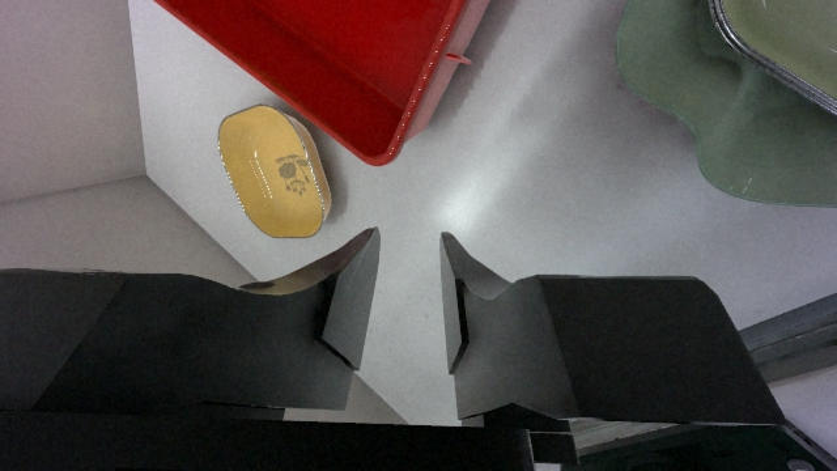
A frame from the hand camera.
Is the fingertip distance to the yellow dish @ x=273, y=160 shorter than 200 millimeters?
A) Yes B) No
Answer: B
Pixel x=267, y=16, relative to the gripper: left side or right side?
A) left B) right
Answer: A
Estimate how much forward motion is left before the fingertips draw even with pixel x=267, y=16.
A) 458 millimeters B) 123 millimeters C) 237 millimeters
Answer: C
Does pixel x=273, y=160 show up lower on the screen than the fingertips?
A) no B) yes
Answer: A
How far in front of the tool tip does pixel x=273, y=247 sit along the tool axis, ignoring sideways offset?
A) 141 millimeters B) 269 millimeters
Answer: A
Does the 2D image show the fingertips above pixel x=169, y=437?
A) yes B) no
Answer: A
